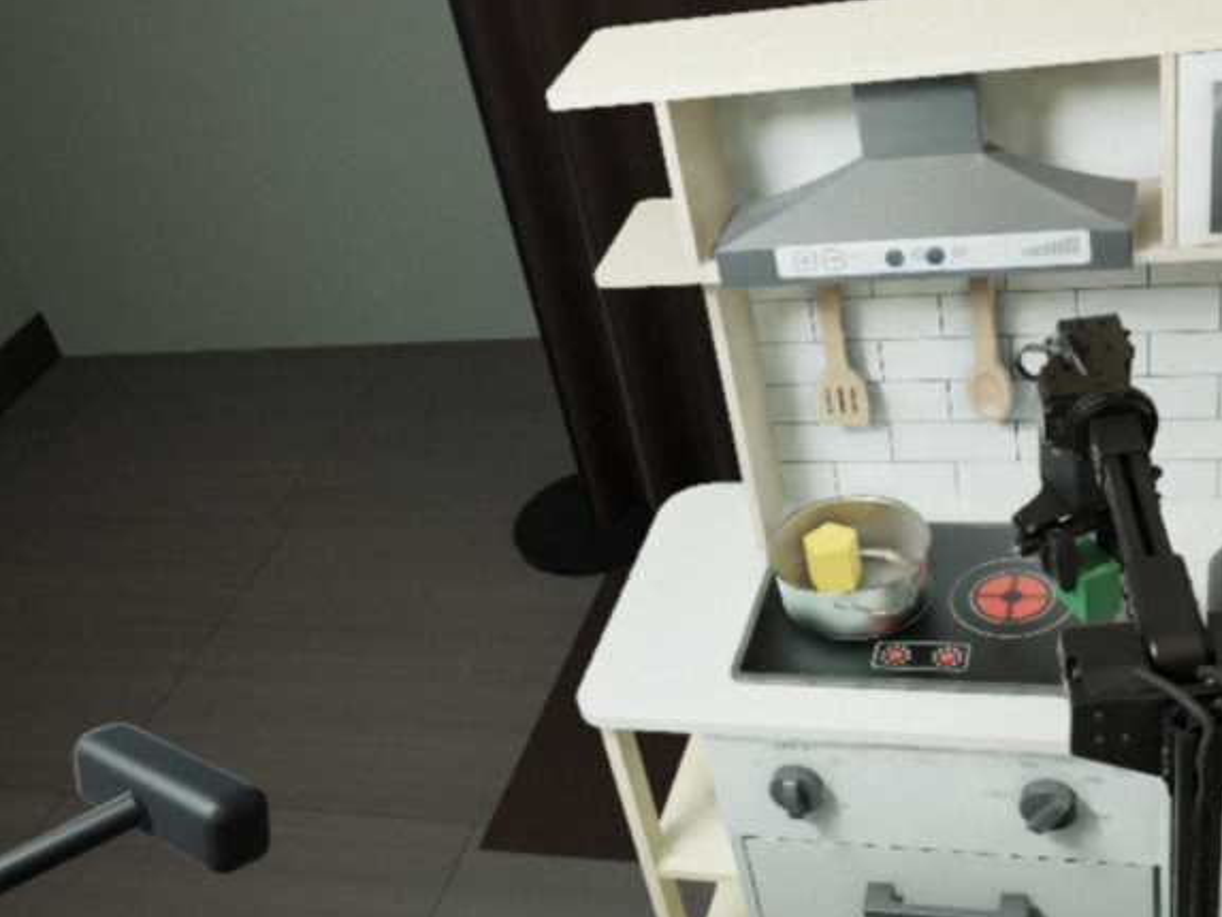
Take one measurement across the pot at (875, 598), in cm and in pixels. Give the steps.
Physical size ≈ 11.5 cm
Edges: (768, 566), (927, 566)
Apparent size = 927 − 768 = 159 px
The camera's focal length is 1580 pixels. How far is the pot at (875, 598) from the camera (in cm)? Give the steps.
Depth = focal length × physical size ÷ apparent size = 1580 × 11.5 ÷ 159 = 114.3 cm
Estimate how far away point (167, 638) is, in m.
2.33
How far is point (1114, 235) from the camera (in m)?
0.99
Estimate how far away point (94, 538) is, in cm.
259.8
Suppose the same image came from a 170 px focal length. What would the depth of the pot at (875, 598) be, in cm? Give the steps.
Depth = focal length × physical size ÷ apparent size = 170 × 11.5 ÷ 159 = 12.3 cm
